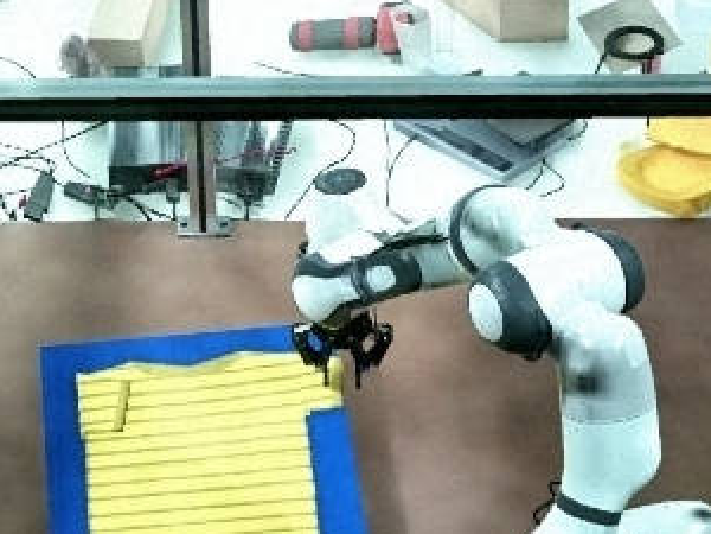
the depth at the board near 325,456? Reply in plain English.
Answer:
The camera is 388 centimetres from the board near 325,456.
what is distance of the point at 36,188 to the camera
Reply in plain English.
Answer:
The point at 36,188 sits about 442 centimetres away.
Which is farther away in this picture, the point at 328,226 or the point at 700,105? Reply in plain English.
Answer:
That would be the point at 328,226.
